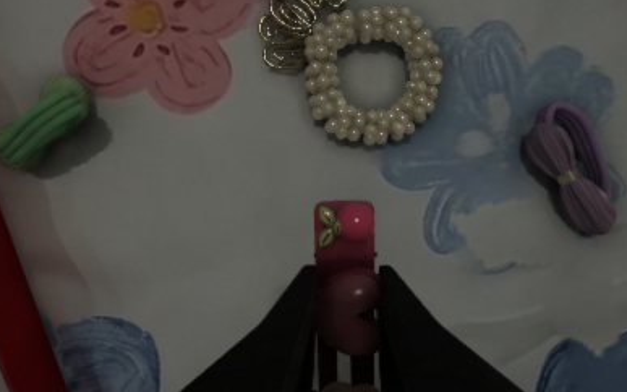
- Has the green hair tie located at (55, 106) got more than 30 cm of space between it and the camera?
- no
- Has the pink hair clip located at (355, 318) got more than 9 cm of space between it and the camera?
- yes
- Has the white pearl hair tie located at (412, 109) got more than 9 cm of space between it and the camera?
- yes
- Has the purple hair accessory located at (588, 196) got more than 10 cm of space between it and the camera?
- yes
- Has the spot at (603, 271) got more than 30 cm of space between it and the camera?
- no
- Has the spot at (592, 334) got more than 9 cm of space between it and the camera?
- yes
